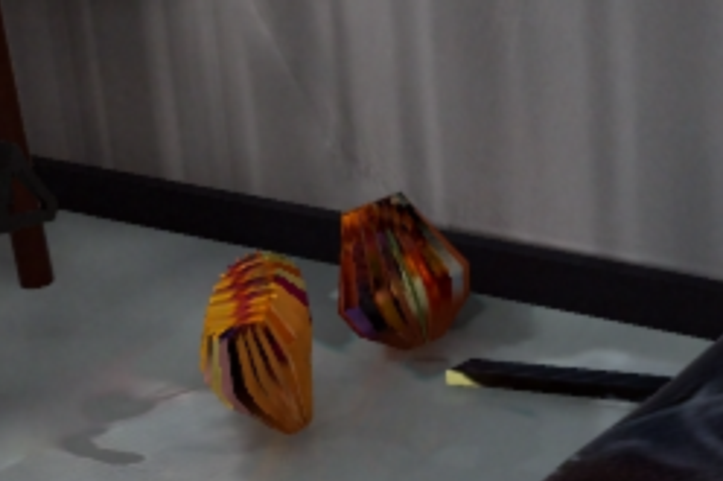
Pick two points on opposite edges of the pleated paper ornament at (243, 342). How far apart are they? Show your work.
Physical span ≈ 9.1 cm
Edges: (201, 342), (311, 342)
Apparent span = 311 − 201 = 110 px
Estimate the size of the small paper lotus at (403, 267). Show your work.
Physical span ≈ 13.1 cm
Edges: (403, 196), (403, 349)
Apparent span = 349 − 196 = 153 px
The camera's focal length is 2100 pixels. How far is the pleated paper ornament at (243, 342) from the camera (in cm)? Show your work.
Distance from the camera = focal length × physical span / apparent span = 2100 × 9.1 / 110 = 173.7 cm
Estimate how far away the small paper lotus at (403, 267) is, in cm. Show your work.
Distance from the camera = focal length × physical span / apparent span = 2100 × 13.1 / 153 = 179.8 cm
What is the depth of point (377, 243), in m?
1.775
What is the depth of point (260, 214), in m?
2.038
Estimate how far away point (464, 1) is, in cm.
180.2
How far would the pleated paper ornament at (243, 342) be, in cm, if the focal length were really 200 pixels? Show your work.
Distance from the camera = focal length × physical span / apparent span = 200 × 9.1 / 110 = 16.5 cm
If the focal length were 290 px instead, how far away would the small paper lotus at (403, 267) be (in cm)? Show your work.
Distance from the camera = focal length × physical span / apparent span = 290 × 13.1 / 153 = 24.8 cm
